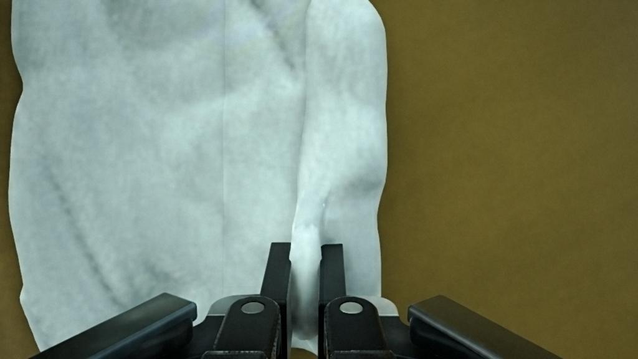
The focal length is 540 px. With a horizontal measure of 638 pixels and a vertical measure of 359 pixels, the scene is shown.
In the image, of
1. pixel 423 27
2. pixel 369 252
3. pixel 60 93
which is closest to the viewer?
pixel 369 252

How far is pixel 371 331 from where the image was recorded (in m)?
0.11

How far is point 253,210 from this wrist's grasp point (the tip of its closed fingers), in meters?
0.04

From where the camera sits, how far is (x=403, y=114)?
22.1cm

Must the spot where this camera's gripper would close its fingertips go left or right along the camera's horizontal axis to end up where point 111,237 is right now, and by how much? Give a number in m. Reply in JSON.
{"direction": "left", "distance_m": 0.072}

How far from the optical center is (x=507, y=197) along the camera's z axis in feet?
0.74

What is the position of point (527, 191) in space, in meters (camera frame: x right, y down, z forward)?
(0.087, 0.005, 0.225)

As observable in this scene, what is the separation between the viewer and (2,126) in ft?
0.71

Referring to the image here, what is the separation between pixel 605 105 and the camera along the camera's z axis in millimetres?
223

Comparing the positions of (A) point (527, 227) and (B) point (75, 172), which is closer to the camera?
(B) point (75, 172)

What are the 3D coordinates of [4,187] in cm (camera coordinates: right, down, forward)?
(-12.7, 0.3, 21.8)

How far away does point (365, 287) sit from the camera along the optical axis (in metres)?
0.17

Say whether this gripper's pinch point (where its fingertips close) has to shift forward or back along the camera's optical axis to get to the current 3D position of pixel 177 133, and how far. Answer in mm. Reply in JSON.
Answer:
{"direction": "forward", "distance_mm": 30}

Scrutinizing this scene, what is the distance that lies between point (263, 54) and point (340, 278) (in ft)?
0.29

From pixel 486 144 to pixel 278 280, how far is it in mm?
124

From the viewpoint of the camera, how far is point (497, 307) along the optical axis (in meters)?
0.23

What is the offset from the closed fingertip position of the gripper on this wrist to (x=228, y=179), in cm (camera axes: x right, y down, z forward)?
(-2.9, -2.9, 3.1)

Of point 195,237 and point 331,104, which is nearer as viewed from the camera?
point 331,104

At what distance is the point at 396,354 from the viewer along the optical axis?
0.11 metres

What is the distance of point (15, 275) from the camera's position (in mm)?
221

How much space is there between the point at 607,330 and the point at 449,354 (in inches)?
6.38

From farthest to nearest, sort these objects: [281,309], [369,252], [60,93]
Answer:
[60,93] → [369,252] → [281,309]

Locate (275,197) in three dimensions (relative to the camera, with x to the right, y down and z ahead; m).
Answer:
(-0.015, 0.006, 0.191)

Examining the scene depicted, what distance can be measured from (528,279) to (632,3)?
12.1 centimetres

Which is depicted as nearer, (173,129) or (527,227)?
(173,129)

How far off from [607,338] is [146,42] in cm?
22.3
